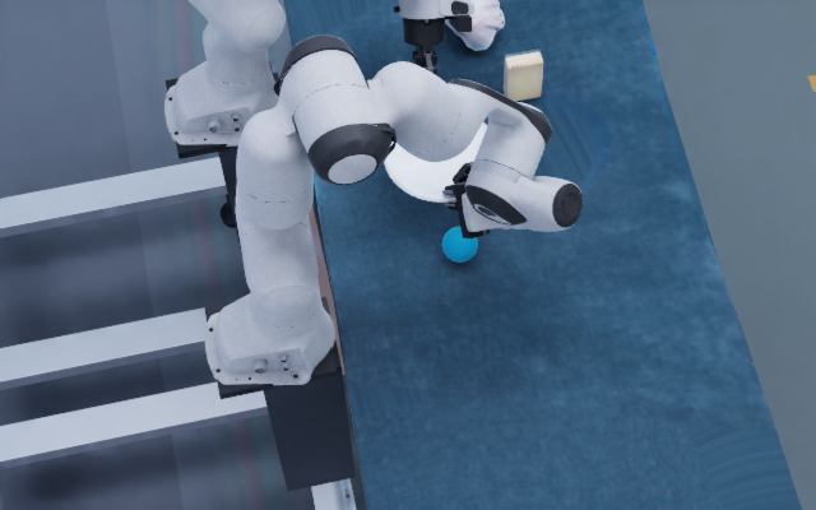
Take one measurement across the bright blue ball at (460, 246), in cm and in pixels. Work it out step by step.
Physical span ≈ 6.2 cm
Edges: (443, 236), (474, 255)
Apparent span = sqrt((474 - 443)^2 + (255 - 236)^2) = 36 px
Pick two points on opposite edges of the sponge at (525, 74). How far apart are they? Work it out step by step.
Physical span ≈ 7.4 cm
Edges: (503, 74), (542, 74)
Apparent span = 542 - 503 = 39 px
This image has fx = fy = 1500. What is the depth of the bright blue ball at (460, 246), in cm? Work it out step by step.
Depth = focal length * physical span / apparent span = 1500 * 6.2 / 36 = 258.3 cm
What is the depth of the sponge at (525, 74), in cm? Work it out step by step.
Depth = focal length * physical span / apparent span = 1500 * 7.4 / 39 = 284.6 cm
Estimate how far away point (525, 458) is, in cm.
249.4
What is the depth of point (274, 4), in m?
2.491
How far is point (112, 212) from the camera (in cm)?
338.9
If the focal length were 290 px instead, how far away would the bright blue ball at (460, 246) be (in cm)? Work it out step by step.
Depth = focal length * physical span / apparent span = 290 * 6.2 / 36 = 49.9 cm
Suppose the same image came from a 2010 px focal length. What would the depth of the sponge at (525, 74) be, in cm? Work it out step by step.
Depth = focal length * physical span / apparent span = 2010 * 7.4 / 39 = 381.4 cm
